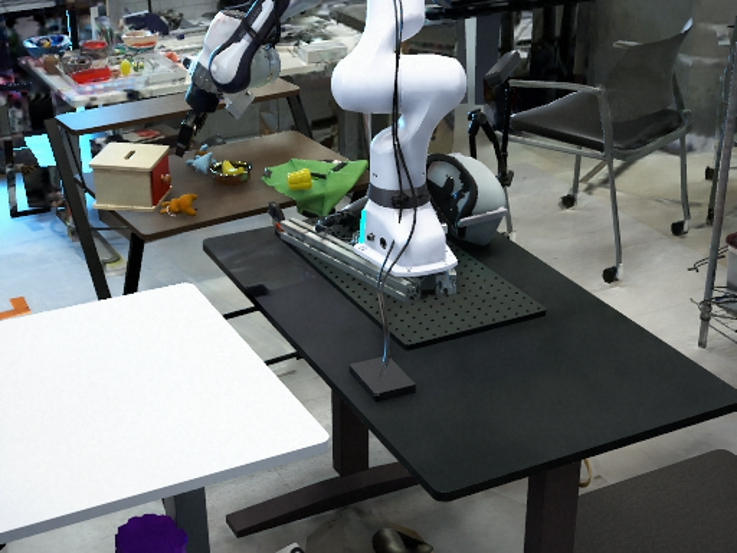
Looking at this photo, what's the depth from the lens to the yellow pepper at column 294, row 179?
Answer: 2.86 metres.
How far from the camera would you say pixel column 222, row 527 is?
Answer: 2.84 metres.
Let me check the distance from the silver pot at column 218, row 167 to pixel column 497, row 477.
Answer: 1.41 metres.
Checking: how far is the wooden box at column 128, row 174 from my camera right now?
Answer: 2.74 metres.
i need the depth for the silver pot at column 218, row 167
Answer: 2.97 metres.
